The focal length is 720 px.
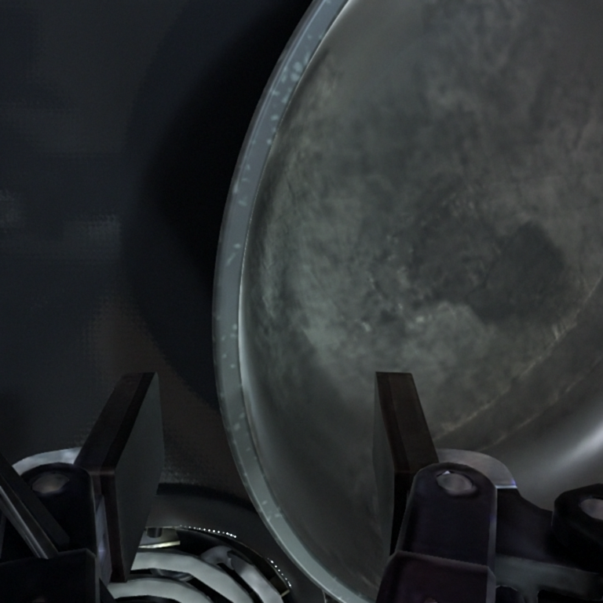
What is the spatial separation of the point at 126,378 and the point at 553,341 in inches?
8.46

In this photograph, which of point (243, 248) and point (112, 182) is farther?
point (112, 182)

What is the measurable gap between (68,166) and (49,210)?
15 millimetres

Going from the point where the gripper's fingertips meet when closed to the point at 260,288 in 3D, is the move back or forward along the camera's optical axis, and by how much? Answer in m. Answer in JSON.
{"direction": "forward", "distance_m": 0.085}

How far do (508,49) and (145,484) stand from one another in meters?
0.199

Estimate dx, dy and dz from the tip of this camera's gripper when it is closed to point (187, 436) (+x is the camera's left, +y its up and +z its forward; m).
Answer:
(0.036, -0.027, 0.119)

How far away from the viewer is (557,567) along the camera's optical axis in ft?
0.307

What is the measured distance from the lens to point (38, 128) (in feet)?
0.711

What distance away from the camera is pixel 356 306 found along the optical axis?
10.19 inches

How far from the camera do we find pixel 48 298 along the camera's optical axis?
0.233m

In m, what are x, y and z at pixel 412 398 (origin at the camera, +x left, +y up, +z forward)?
(-0.020, -0.018, 0.131)

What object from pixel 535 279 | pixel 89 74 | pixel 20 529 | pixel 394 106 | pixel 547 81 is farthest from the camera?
pixel 535 279

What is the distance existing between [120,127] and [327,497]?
0.470 ft

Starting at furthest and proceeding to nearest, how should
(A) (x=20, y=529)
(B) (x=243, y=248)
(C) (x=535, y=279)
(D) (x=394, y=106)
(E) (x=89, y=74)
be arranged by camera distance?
(C) (x=535, y=279), (D) (x=394, y=106), (E) (x=89, y=74), (B) (x=243, y=248), (A) (x=20, y=529)

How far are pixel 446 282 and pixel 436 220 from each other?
0.025 metres

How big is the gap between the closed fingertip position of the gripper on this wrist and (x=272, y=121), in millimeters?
68

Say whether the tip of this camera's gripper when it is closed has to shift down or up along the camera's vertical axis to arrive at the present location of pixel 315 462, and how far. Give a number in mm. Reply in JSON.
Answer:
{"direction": "down", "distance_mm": 35}

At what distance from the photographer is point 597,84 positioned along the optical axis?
27.1 centimetres

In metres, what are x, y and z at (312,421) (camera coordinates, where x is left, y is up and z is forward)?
(-0.004, -0.043, 0.260)

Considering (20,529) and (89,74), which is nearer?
(20,529)

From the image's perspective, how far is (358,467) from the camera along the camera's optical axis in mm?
274

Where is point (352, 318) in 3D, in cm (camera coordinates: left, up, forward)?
(-1.9, -0.6, 26.0)

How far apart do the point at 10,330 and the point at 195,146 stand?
0.085 meters

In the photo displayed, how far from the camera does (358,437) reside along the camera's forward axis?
27.5cm

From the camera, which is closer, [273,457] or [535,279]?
[273,457]

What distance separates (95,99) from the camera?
8.68 inches

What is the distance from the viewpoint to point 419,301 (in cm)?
26.9
